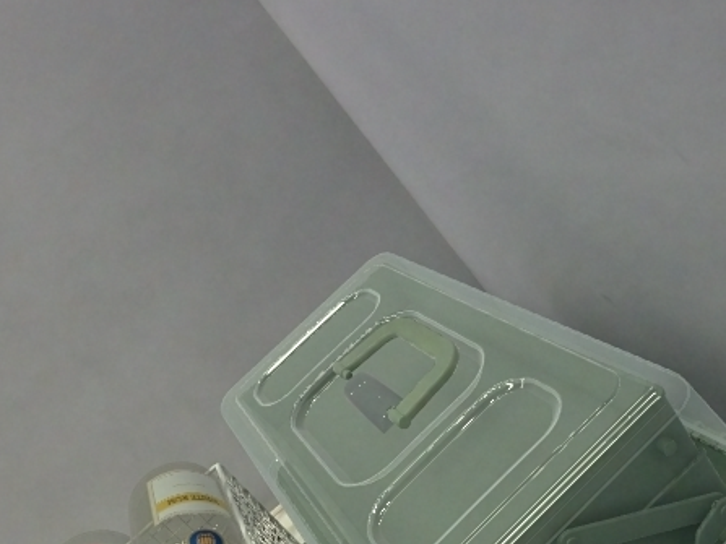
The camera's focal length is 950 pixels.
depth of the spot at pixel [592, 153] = 21.5 in
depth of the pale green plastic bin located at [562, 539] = 17.4 in
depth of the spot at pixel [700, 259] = 20.9 in
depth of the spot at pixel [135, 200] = 36.4 in
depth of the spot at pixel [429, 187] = 36.6 in
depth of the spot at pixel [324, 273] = 39.4 in
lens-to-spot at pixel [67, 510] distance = 38.1 in
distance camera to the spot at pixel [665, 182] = 19.6 in
